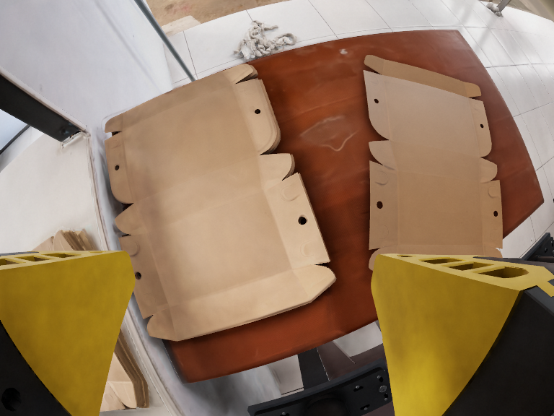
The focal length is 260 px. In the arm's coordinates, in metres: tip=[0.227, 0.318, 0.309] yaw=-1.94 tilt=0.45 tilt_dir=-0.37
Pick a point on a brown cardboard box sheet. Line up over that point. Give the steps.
Brown cardboard box sheet: pixel (237, 254)
Spot straight below the gripper: (269, 249)
Offset right in the image: about -0.040 m
Offset up in the image: about -0.007 m
Image right, in the arm's axes = (cos(yaw), sin(yaw)) = (cos(-1.94), sin(-1.94)) = (-0.361, -0.933)
Image up, in the arm's axes = (-sin(yaw), cos(yaw)) = (0.933, -0.361)
Move = offset right * image right + offset up * image up = -0.040 * (-0.361, -0.933) + (-0.007) * (0.933, -0.361) = (0.008, 0.040) m
Goal = tip + move = (0.227, 0.318) + (0.008, 0.040) = (0.235, 0.358) m
Distance to move = sqrt(0.008^2 + 0.040^2) = 0.041 m
Lined up before moving (within 0.02 m)? 0.041 >= 0.02, so no
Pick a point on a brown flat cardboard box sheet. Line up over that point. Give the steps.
Brown flat cardboard box sheet: pixel (425, 207)
Spot straight below the gripper: (269, 249)
Offset right in the image: about 0.235 m
Offset up in the image: about 0.055 m
Image right, in the arm's axes = (cos(yaw), sin(yaw)) = (cos(-1.94), sin(-1.94)) = (-0.361, -0.933)
Image up, in the arm's axes = (-sin(yaw), cos(yaw)) = (0.933, -0.361)
Move = offset right * image right + offset up * image up = 0.235 * (-0.361, -0.933) + 0.055 * (0.933, -0.361) = (-0.034, -0.239) m
Goal = tip + move = (0.227, 0.318) + (-0.034, -0.239) = (0.193, 0.079) m
Distance to move = sqrt((-0.034)^2 + (-0.239)^2) = 0.241 m
Lined up before moving (within 0.02 m)? 0.241 >= 0.02, so no
